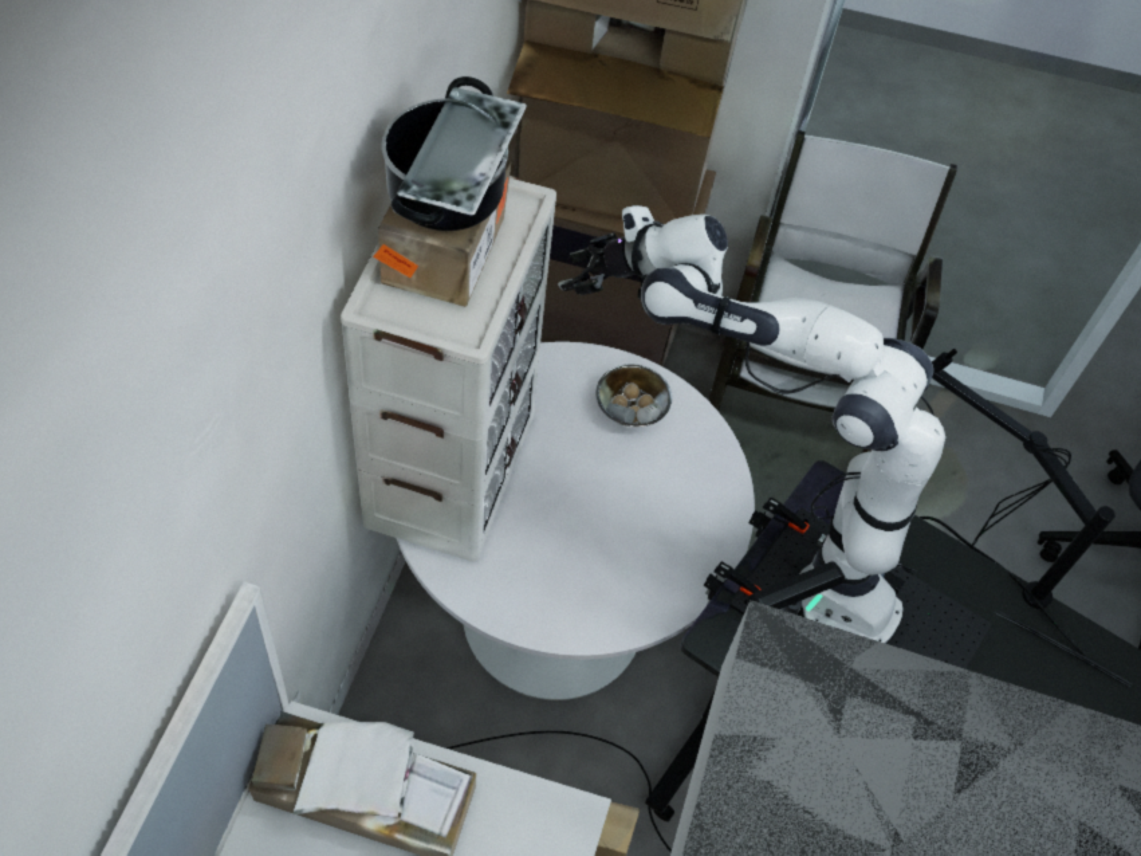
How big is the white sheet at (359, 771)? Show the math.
Actual size ≈ 20.6 cm
Endpoints: (308, 762), (403, 780)
Size in pixels = √((403 - 308)² + (780 - 762)²) = 97 px
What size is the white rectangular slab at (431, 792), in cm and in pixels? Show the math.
Actual size ≈ 13.9 cm
Endpoints: (418, 827), (443, 765)
Size in pixels = √((443 - 418)² + (827 - 765)²) = 67 px
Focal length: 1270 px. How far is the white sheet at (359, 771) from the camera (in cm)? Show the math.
Depth = focal length × actual size / size in pixels = 1270 × 20.6 / 97 = 269.7 cm
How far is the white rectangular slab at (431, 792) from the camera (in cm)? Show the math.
Depth = focal length × actual size / size in pixels = 1270 × 13.9 / 67 = 263.5 cm
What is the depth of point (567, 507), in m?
3.165
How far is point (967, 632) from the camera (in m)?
2.709
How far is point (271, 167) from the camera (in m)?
2.034
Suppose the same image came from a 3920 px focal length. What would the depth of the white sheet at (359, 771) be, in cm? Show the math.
Depth = focal length × actual size / size in pixels = 3920 × 20.6 / 97 = 832.5 cm
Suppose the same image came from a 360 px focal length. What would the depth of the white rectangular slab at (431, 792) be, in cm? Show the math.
Depth = focal length × actual size / size in pixels = 360 × 13.9 / 67 = 74.7 cm
